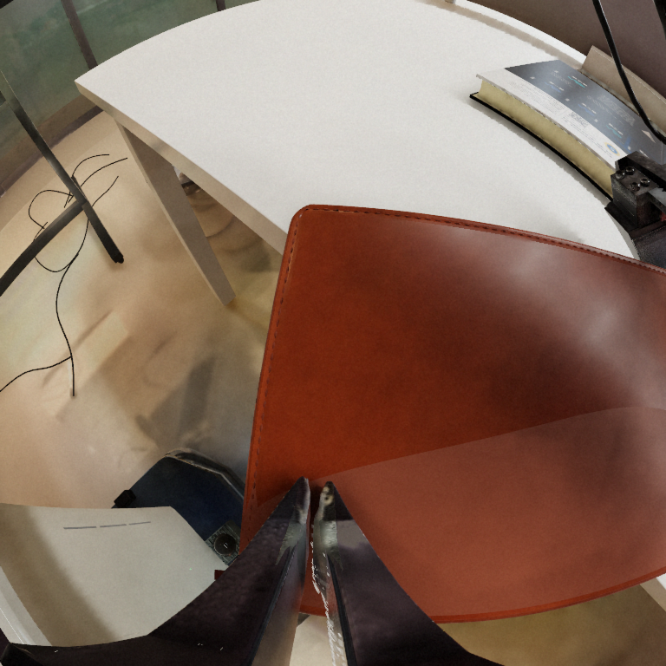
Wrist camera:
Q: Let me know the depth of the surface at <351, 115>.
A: 0.178 meters
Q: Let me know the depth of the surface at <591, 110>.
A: 0.179 meters
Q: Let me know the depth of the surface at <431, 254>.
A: 0.107 meters
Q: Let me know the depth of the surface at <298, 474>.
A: 0.093 meters
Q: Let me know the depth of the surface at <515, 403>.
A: 0.092 meters
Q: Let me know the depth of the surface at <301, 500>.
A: 0.074 meters
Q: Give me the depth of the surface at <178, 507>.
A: 0.621 meters
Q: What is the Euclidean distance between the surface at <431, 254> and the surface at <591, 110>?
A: 0.276 meters
